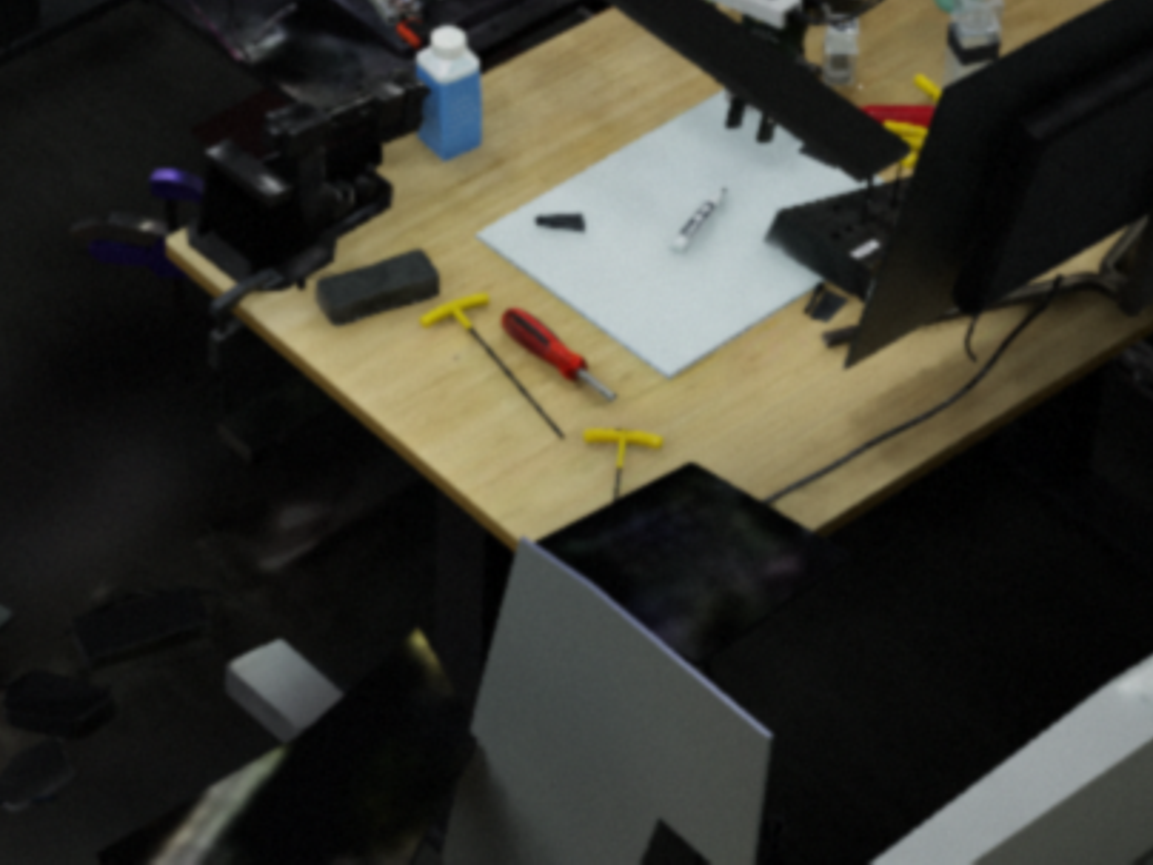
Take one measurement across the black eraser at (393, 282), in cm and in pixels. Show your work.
True size ≈ 13.0 cm
Edges: (319, 305), (436, 270)
Apparent size = sqrt((436 - 319)^2 + (305 - 270)^2) = 122 px
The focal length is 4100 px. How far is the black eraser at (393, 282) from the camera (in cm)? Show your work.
Distance = focal length * true size / apparent size = 4100 * 13.0 / 122 = 436.9 cm
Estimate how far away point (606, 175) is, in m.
4.49
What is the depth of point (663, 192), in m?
4.47
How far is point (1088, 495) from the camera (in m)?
5.17
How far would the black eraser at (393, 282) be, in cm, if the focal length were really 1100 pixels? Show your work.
Distance = focal length * true size / apparent size = 1100 * 13.0 / 122 = 117.2 cm
